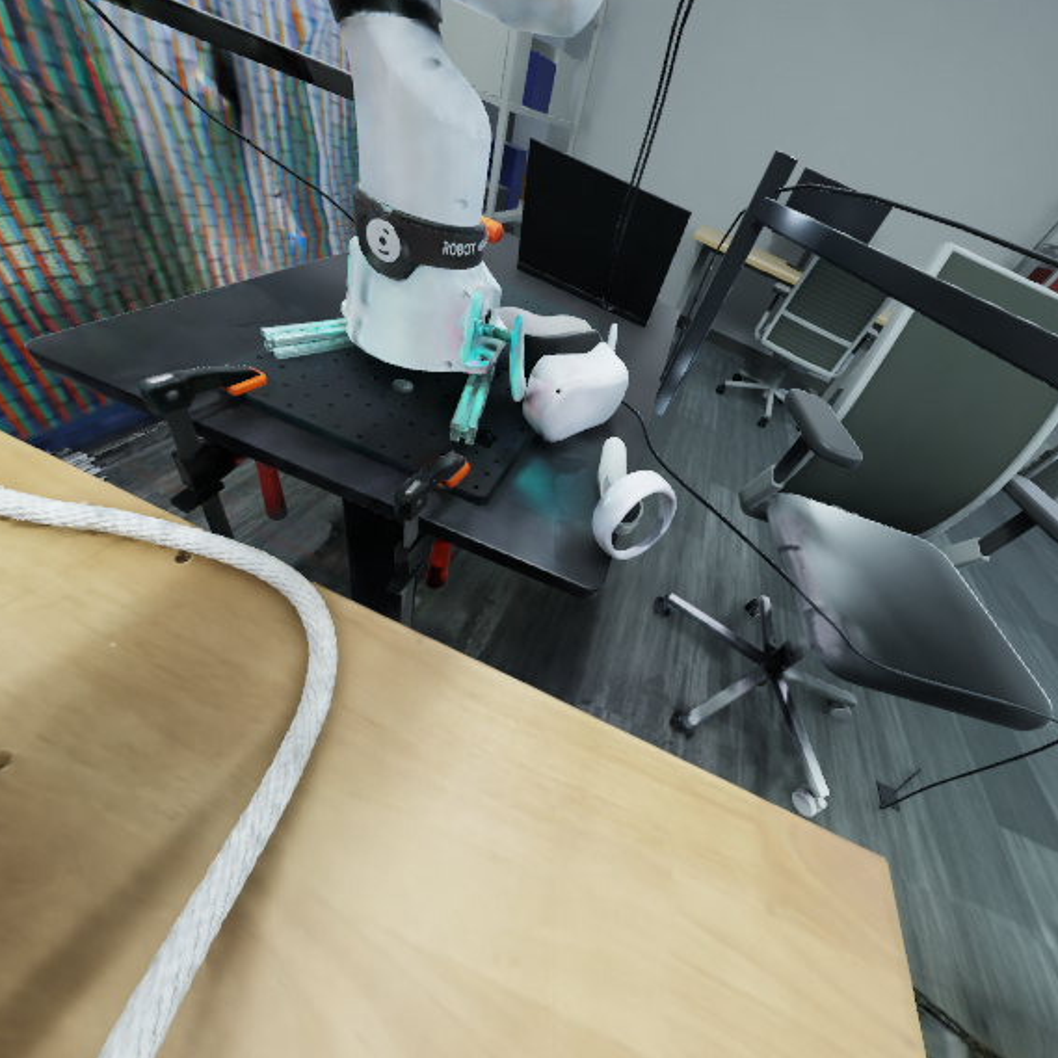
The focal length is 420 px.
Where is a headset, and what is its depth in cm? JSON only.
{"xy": [547, 389], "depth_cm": 48.0}
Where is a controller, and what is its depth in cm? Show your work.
Location: (612, 491)
Opposite edges: (593, 534), (650, 470)
Apparent size = √((650 − 593)² + (534 − 470)²) = 86 px
Real size ≈ 8.3 cm
Distance = focal length × real size / apparent size = 420 × 8.3 / 86 = 40.5 cm
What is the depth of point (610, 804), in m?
0.28
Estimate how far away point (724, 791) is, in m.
0.31
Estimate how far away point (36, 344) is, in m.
0.39
